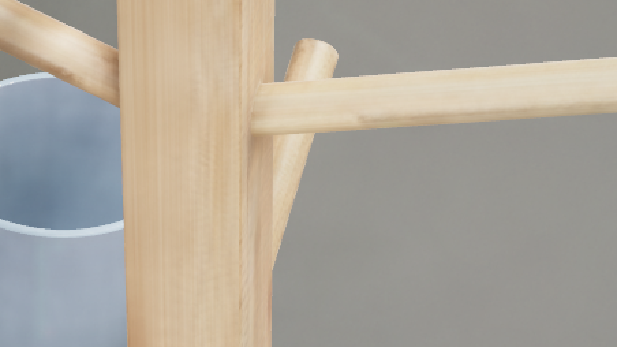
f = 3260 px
Is the spot at pixel (x=11, y=272) located more distant from the camera compared to the wooden mug rack seen at (x=209, y=275)?
[1] Yes [2] No
[1] Yes
Quick check: how far is the spot at pixel (x=595, y=131) from the wooden mug rack seen at (x=209, y=275)?
[1] 52.8 centimeters [2] 348.0 centimeters [3] 99.0 centimeters [4] 185.7 centimeters
[1] 52.8 centimeters
Between the spot at pixel (x=169, y=170) and the spot at pixel (x=100, y=279), what's closest to the camera?
[1] the spot at pixel (x=169, y=170) [2] the spot at pixel (x=100, y=279)
[1] the spot at pixel (x=169, y=170)
Where along the depth axis is the spot at pixel (x=479, y=293), counting from the camera?
[1] 189.9 centimeters [2] 109.2 centimeters [3] 574.2 centimeters [4] 330.2 centimeters
[2] 109.2 centimeters
I want to know how far the spot at pixel (x=595, y=131) is from the camera.
[1] 116.2 centimeters [2] 242.3 centimeters
[1] 116.2 centimeters
